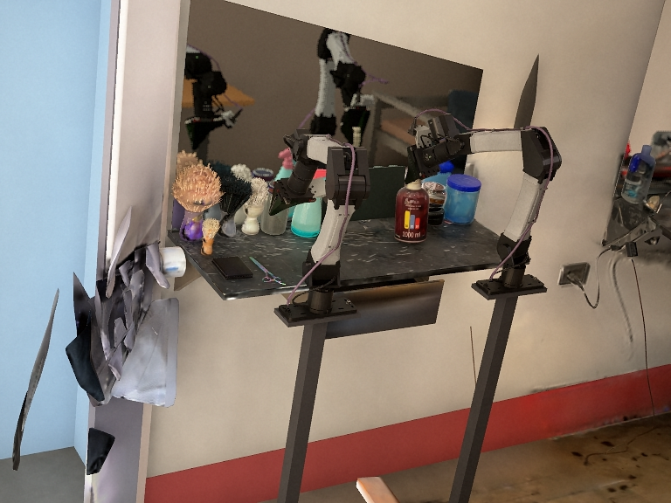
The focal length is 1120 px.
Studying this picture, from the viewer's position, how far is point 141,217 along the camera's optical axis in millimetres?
2951

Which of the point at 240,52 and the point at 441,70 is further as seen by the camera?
the point at 441,70

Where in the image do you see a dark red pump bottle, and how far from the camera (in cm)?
(410,200), 329.5 cm

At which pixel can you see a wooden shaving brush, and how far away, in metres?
(213, 229), 3.044 metres

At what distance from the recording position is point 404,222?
3.321 meters

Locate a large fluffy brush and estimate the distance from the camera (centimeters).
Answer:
(197,193), 305.4 centimeters

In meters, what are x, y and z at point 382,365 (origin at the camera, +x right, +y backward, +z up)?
(0.160, -3.831, -0.390)

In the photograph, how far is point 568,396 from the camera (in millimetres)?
4395

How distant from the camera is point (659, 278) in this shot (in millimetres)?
4378

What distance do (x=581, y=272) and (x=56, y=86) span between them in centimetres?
198.7

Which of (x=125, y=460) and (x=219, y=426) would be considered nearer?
(x=125, y=460)

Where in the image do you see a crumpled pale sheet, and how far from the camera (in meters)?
(143, 373), 3.106 meters

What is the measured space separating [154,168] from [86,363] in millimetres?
546

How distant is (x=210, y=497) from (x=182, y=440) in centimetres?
27.2

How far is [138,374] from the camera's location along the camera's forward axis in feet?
10.163

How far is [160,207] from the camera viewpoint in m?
3.004

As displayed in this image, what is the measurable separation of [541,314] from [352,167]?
1739 millimetres

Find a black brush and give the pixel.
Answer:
(230, 197)

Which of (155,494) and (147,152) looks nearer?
(147,152)

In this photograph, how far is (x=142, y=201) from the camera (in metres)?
2.935

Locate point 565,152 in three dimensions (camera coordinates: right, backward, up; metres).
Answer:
(0.789, -3.845, 0.340)

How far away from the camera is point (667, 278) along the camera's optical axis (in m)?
4.405

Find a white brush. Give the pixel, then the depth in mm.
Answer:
[252,209], 3204 mm
